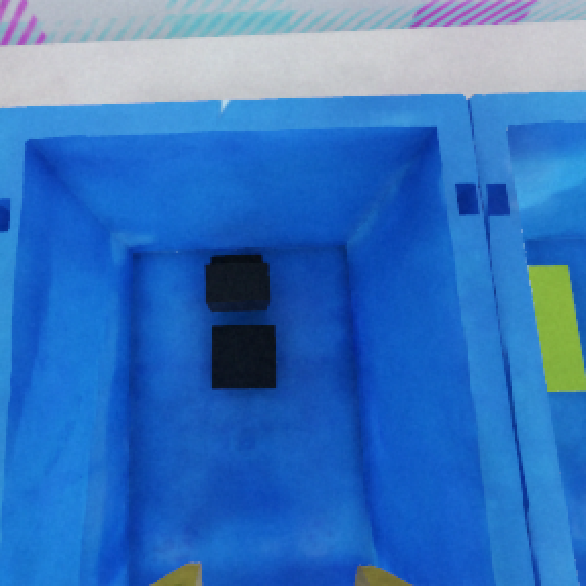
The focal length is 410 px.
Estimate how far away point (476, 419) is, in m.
0.11
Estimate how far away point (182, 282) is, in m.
0.23
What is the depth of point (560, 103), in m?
0.13
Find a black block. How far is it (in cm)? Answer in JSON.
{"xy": [252, 366], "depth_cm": 20.0}
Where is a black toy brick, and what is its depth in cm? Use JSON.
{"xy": [241, 286], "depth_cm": 19.9}
